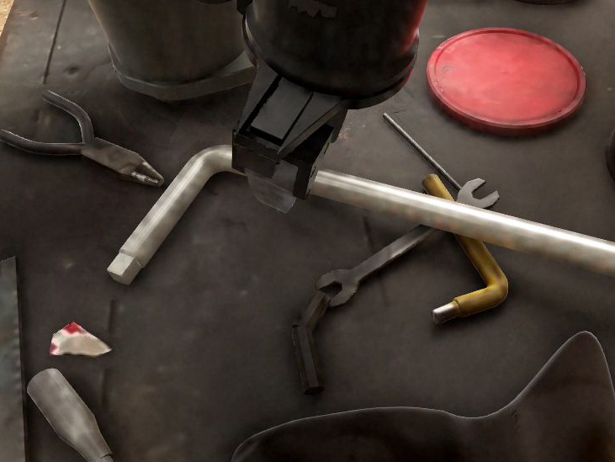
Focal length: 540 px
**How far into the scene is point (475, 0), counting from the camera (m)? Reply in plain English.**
Roughly 0.460 m from the viewpoint.

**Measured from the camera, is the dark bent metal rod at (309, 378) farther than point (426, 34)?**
no

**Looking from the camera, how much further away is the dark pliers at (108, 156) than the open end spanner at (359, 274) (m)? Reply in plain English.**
Something like 0.057 m.

